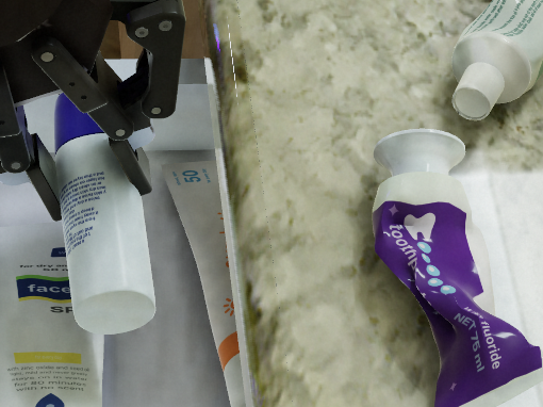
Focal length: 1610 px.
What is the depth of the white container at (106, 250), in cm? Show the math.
Physical size: about 8.9 cm
Opposite edges: (91, 134), (117, 333)
Size in the image = sqrt((117 - 91)^2 + (333 - 134)^2) = 201 px
Depth = focal length * physical size / size in the image = 1610 * 8.9 / 201 = 71.3 cm
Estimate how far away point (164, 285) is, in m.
0.78
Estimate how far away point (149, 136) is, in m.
0.69
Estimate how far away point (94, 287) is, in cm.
67.0
